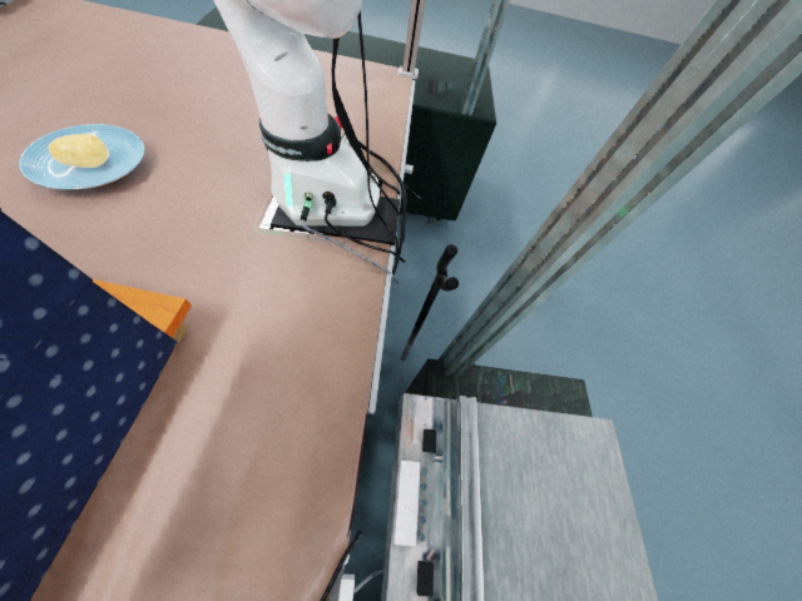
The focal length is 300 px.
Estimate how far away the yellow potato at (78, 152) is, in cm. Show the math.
True span ≈ 5.9 cm
Opposite edges: (78, 134), (78, 166)
Span in the image = 166 - 134 = 32 px
Depth = focal length · true span / span in the image = 300 · 5.9 / 32 = 55.3 cm
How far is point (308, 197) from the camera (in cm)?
56.5
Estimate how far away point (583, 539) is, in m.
0.481
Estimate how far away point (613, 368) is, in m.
1.432
